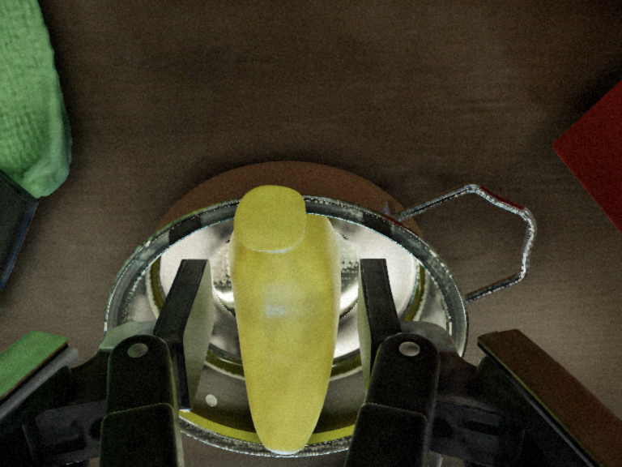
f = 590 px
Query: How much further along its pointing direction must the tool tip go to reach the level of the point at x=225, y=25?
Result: 0.7 centimetres.
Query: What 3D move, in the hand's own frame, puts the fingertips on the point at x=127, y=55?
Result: Left 3.8 centimetres, then up 6.2 centimetres, then forward 0.8 centimetres.
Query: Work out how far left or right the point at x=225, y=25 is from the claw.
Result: Left 1.3 centimetres.
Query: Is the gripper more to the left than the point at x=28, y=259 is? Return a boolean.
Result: False
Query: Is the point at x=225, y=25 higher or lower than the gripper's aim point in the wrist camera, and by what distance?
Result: Up 6.9 centimetres.
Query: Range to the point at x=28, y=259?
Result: 18.3 centimetres.
